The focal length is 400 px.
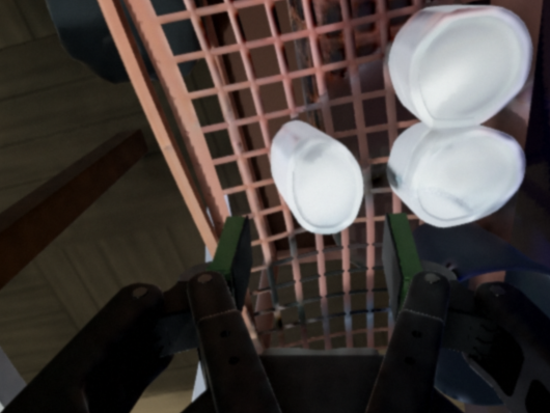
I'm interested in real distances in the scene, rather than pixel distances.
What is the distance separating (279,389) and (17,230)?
32.3 centimetres

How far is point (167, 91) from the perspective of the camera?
8.83 inches

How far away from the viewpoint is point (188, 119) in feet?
0.76

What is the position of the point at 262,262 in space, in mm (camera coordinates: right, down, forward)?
(-20, 91, 670)

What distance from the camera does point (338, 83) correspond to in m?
0.24

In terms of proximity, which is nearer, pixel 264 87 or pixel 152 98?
pixel 152 98

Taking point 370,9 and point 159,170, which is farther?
point 159,170

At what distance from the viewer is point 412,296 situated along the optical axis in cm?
11.5

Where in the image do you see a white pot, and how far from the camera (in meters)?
(313, 173), 0.208 meters

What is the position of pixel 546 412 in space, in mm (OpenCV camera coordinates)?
(71, 54, 101)

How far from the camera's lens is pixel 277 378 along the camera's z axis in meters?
0.10

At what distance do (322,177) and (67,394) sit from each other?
0.15 meters

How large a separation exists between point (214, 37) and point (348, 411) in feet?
1.10

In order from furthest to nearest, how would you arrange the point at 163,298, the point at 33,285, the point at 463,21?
the point at 33,285 > the point at 463,21 > the point at 163,298

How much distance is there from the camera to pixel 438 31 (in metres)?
0.17

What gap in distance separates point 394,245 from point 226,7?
0.485 feet

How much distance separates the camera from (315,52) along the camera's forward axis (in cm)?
21.7

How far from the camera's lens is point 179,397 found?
32.90 inches
